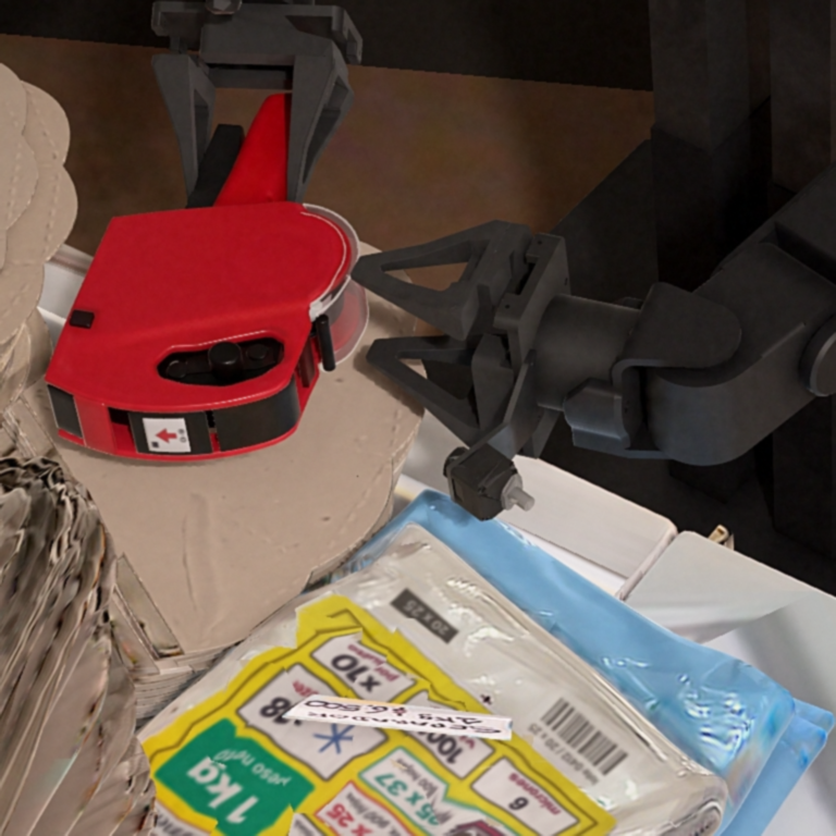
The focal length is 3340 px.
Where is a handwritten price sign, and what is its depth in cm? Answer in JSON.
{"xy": [440, 720], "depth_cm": 157.7}
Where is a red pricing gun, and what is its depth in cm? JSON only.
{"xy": [281, 291], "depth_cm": 167.0}
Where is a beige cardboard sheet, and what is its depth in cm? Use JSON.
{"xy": [24, 262], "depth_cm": 192.5}
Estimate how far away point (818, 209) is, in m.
1.657
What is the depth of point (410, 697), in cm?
161.9
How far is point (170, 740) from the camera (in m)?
1.620
